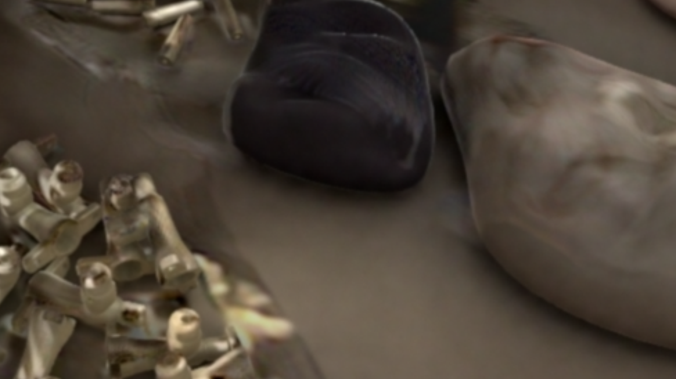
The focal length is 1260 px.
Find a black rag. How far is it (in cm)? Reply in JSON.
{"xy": [371, 119], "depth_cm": 46.6}
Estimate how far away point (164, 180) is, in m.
0.480
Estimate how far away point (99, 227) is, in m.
0.467
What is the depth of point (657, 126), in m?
0.466
